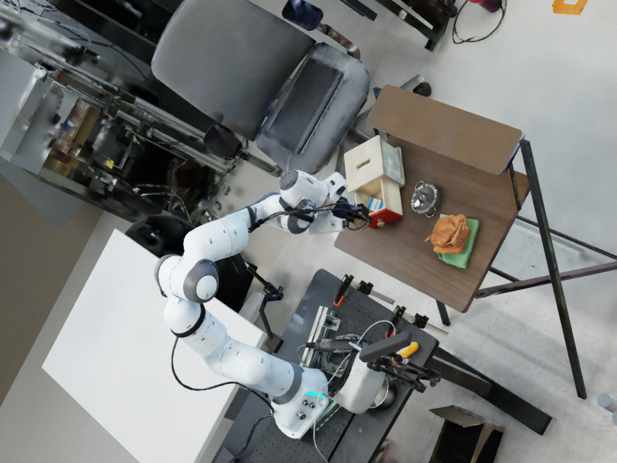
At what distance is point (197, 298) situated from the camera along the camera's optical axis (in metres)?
3.452

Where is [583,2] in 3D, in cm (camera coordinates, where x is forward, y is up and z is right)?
(477.4, 85.7, 103.0)

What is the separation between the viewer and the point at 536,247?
4531 millimetres

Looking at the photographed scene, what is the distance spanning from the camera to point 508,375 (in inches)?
174.16

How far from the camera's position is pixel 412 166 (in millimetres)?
4081

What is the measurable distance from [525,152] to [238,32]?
1610 millimetres

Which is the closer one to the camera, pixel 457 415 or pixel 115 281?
pixel 457 415

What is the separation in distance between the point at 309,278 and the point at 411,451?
3.188 feet

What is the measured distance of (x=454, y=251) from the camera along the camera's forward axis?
3.771 m

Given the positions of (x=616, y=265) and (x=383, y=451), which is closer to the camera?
(x=616, y=265)

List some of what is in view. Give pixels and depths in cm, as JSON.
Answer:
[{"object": "open cardboard box", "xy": [468, 442], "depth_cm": 428.4}, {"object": "orange cloth", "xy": [455, 235], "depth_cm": 375.1}]

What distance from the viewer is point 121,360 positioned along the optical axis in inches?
187.13

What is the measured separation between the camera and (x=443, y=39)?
5.217m

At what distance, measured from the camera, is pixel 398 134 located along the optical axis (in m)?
3.990

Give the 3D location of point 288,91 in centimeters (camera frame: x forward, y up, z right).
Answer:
(503.2, 55.1, -7.7)

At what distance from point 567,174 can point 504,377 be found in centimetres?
75.9

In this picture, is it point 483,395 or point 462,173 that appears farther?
point 483,395

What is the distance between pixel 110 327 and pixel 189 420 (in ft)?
2.186
